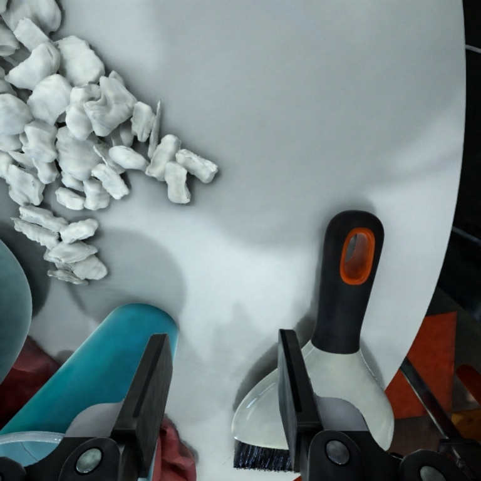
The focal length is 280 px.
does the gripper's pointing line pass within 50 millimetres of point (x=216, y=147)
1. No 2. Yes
1
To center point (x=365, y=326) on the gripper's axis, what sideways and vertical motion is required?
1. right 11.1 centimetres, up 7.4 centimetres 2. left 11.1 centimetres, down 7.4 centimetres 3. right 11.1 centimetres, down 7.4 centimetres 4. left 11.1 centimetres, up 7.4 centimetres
3
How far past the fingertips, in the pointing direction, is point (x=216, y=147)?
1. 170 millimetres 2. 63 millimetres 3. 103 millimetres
3
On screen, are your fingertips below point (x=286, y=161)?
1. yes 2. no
1
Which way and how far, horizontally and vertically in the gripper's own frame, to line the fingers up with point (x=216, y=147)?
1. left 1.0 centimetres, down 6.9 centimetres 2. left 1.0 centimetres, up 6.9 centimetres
2
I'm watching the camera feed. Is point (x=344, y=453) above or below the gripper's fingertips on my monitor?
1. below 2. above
1
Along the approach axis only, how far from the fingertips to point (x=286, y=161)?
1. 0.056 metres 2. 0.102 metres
2
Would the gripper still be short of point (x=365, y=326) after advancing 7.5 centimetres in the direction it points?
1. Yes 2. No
1
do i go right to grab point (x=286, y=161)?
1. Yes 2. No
1
